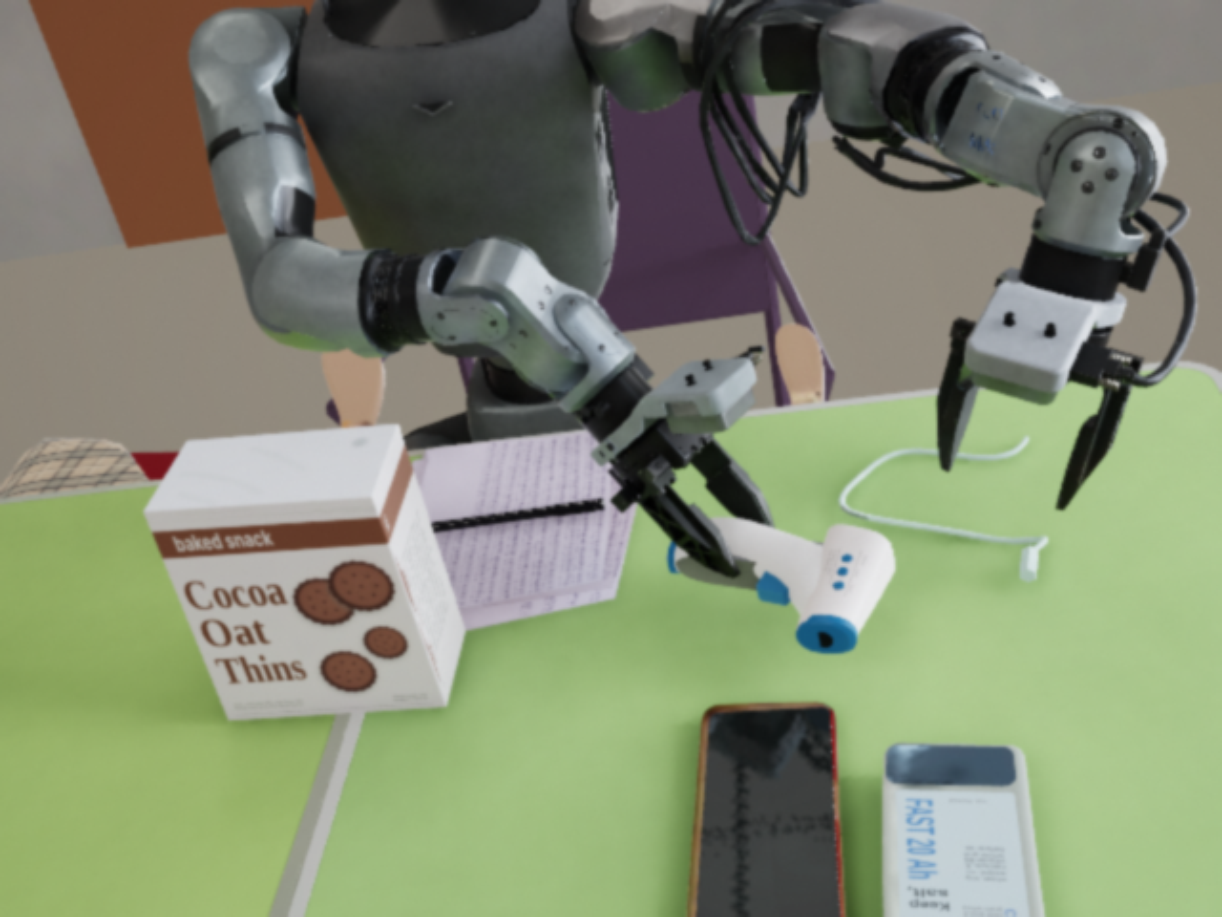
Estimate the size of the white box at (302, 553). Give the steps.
True span ≈ 18.4 cm
Opposite edges: (293, 431), (316, 714)
Apparent span = √((316 − 293)² + (714 − 431)²) = 284 px
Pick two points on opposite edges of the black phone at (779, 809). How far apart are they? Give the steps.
True span ≈ 7.7 cm
Opposite edges: (695, 809), (840, 809)
Apparent span = 840 − 695 = 145 px
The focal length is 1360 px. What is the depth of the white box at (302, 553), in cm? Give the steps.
Distance from the camera = focal length × true span / apparent span = 1360 × 18.4 / 284 = 88.1 cm
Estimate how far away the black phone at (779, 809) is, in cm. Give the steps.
Distance from the camera = focal length × true span / apparent span = 1360 × 7.7 / 145 = 72.2 cm
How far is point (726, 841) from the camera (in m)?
0.705
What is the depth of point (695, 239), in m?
1.585
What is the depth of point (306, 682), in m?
0.843
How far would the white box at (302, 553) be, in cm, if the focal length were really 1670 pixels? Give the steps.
Distance from the camera = focal length × true span / apparent span = 1670 × 18.4 / 284 = 108.2 cm
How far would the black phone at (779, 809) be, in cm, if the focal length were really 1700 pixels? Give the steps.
Distance from the camera = focal length × true span / apparent span = 1700 × 7.7 / 145 = 90.3 cm
